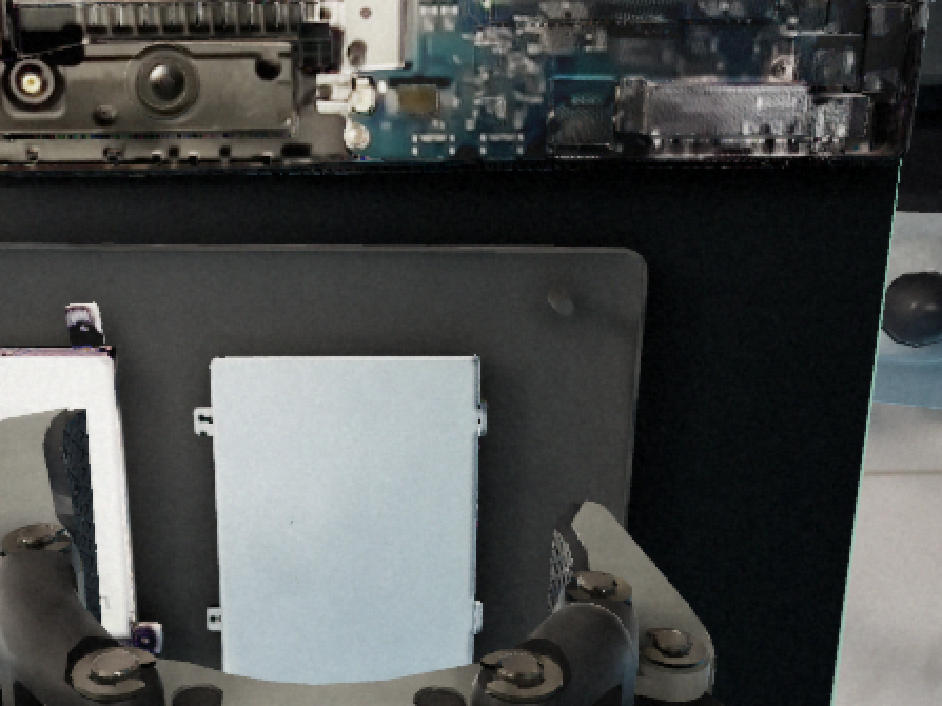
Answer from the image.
- offset to the spot at column 66, row 112, gripper frame (centimeters; positive means left and down and forward): [6.6, -6.0, 11.1]
- end effector to the spot at column 403, row 62 axial (centimeters): 11.6
- the spot at column 403, row 62 left or right of hand: right
